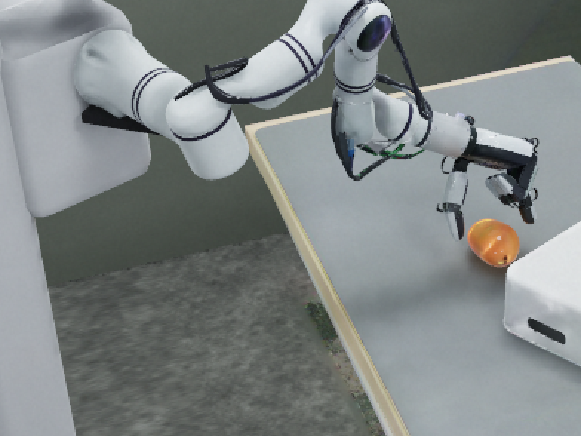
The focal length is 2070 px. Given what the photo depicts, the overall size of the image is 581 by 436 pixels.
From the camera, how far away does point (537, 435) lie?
8.919 feet

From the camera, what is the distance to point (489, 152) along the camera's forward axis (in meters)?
2.976

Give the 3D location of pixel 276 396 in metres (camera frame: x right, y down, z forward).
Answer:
(-0.028, 0.358, 4.158)

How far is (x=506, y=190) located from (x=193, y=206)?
5.529 ft

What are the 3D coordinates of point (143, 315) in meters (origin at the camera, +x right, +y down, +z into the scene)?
(-0.317, 0.209, 4.460)

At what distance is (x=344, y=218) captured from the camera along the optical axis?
3233mm

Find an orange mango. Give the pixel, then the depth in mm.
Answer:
[498, 236], 3038 mm

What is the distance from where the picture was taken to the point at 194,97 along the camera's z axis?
2.658 m

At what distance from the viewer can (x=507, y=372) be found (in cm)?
284.3

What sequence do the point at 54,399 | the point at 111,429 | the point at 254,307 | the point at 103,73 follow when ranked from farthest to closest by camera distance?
1. the point at 254,307
2. the point at 111,429
3. the point at 54,399
4. the point at 103,73

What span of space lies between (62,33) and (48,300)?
0.407m

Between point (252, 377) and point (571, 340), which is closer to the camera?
point (571, 340)

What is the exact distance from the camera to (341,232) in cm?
320.0

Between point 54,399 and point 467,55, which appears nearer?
point 54,399

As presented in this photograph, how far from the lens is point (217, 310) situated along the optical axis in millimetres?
4446

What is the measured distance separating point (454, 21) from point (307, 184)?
51.33 inches

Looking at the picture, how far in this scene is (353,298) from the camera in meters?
3.038

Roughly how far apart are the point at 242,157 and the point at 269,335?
168.0cm
